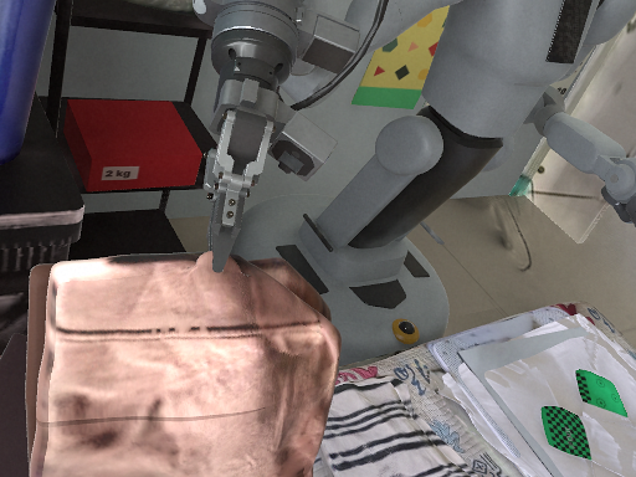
d(the white dotted mat located at (544, 317), the red box located at (160, 142)): 915 mm.
d(the grey board located at (528, 348), pixel (42, 426)): 1092 mm.
d(pixel (365, 406), pixel (160, 362)): 641 mm.
d(pixel (308, 461), pixel (170, 399)): 178 mm.
d(pixel (399, 276), pixel (196, 471)): 1213 mm.
the red box located at (160, 142) z-depth: 1398 mm.
